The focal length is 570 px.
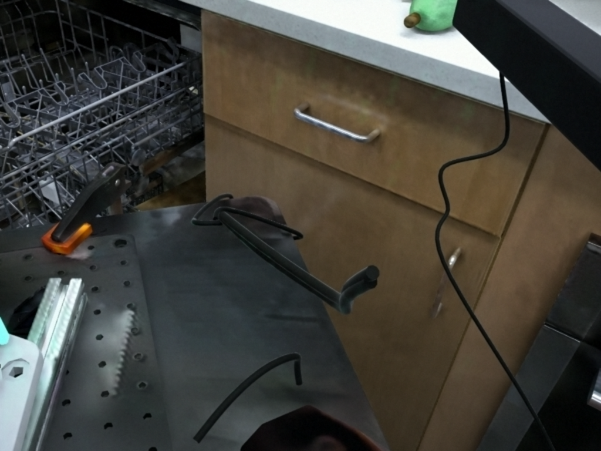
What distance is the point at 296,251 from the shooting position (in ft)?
1.768

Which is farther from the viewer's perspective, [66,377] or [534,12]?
[66,377]

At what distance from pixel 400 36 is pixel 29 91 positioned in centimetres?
94.0

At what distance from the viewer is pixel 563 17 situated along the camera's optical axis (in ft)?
0.609

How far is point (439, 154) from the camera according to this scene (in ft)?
2.160

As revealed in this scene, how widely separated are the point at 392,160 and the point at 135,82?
1.337ft

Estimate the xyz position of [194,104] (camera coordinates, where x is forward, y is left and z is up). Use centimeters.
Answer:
(103.0, 19.1, 21.8)

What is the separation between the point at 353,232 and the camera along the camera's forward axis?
799 mm

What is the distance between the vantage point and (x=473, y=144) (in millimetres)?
629

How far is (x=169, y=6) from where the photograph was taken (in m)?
0.847

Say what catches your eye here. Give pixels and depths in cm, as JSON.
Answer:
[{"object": "black cord", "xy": [500, 359], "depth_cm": 50.8}, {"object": "dishwasher rack", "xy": [144, 85], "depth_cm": 85.0}]

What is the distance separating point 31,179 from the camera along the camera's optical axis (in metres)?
1.343

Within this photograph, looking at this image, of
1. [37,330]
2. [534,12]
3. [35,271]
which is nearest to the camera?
[534,12]

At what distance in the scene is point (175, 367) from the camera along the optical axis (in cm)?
43.2

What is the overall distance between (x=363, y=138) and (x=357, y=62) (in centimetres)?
8.7

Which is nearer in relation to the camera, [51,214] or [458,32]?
[458,32]

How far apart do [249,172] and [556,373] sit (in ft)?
1.623

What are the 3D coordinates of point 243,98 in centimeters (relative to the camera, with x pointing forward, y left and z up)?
(78.2, 7.9, 17.4)
